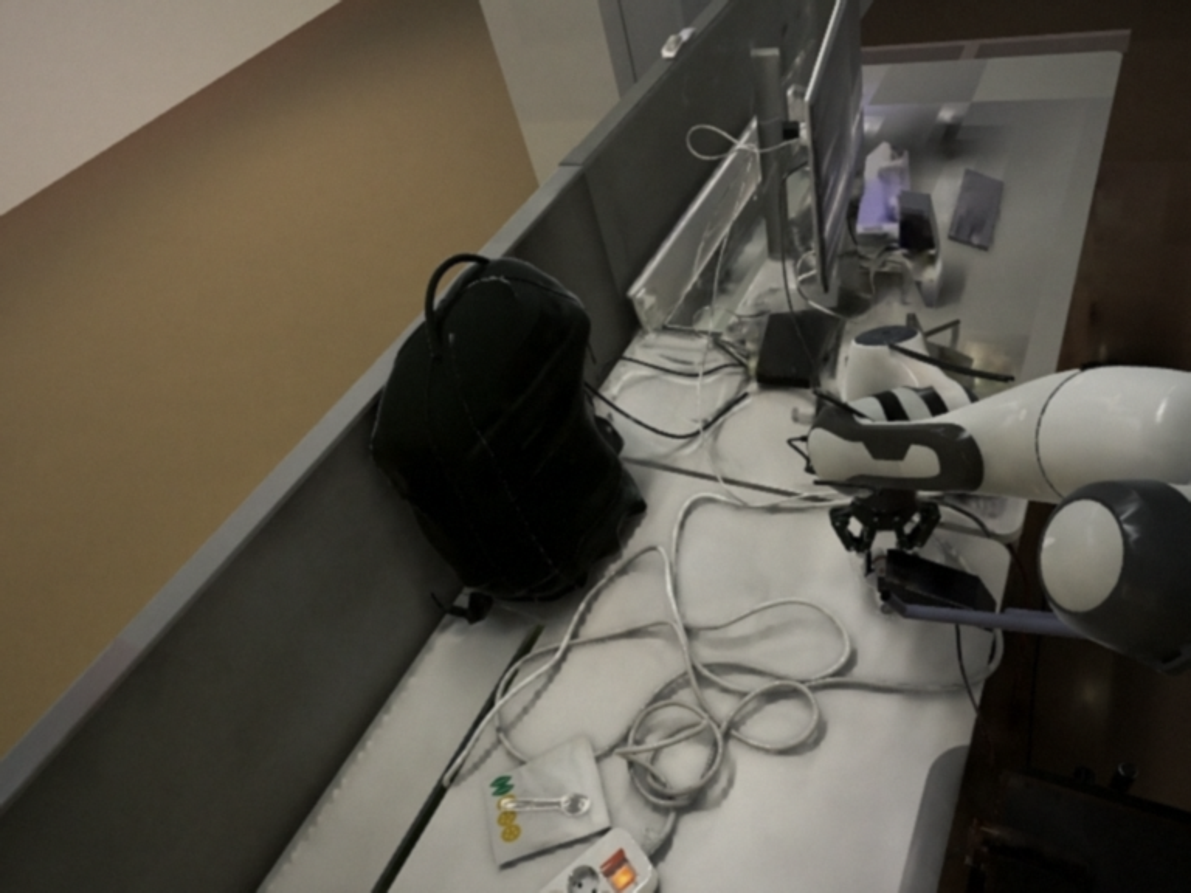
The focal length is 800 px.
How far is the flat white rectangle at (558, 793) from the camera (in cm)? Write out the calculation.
Real span ≈ 15.2 cm
Edges: (488, 817), (600, 780)
Span in the image = √((600 - 488)² + (817 - 780)²) = 118 px
Depth = focal length · real span / span in the image = 800 · 15.2 / 118 = 103.1 cm
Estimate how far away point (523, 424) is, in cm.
109.5
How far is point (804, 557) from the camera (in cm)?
119.6
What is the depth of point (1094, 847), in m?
0.823
